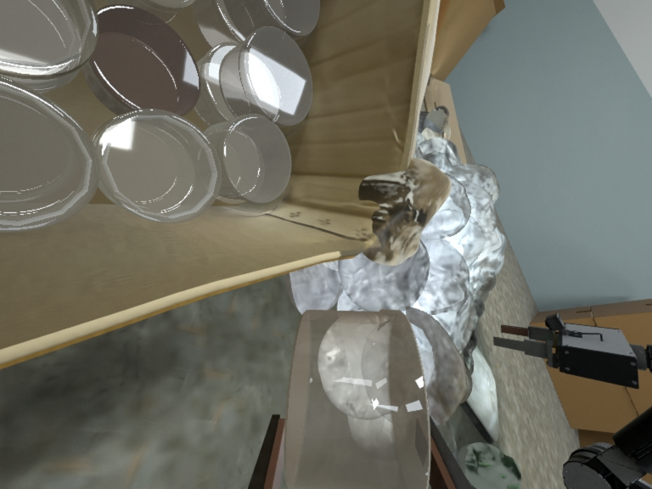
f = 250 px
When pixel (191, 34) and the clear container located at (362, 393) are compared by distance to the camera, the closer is the clear container located at (362, 393).
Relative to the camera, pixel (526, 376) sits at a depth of one hundred twenty-two centimetres.
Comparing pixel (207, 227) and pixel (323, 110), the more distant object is pixel (323, 110).
